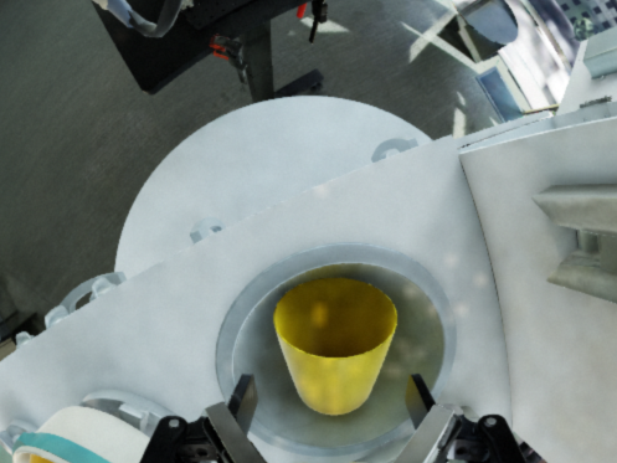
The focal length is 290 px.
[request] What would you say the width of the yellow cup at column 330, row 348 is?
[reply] 7.1 cm
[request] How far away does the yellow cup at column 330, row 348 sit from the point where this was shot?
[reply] 23.5 cm
